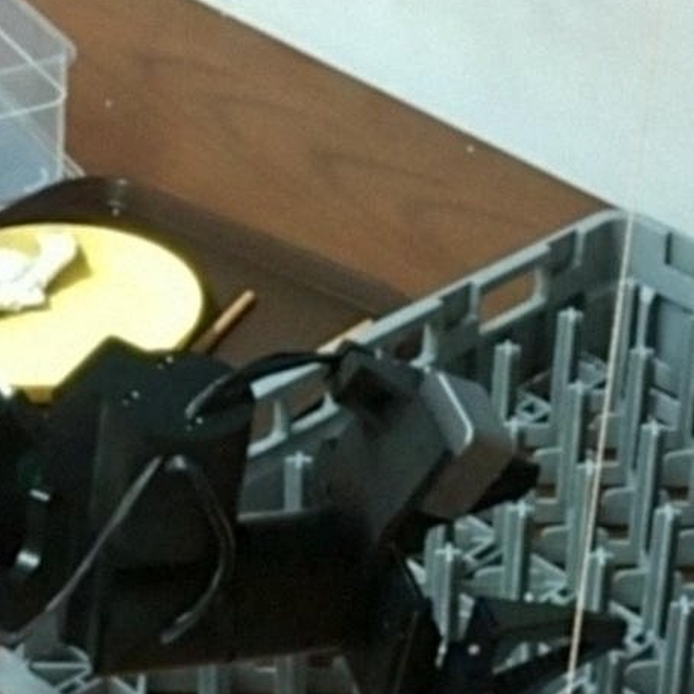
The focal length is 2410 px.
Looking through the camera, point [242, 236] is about 1.59 m away.
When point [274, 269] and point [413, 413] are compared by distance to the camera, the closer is point [413, 413].
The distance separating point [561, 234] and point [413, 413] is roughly 0.54 m.
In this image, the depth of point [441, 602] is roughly 1.19 m.
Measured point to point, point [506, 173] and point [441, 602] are 0.57 m apart.
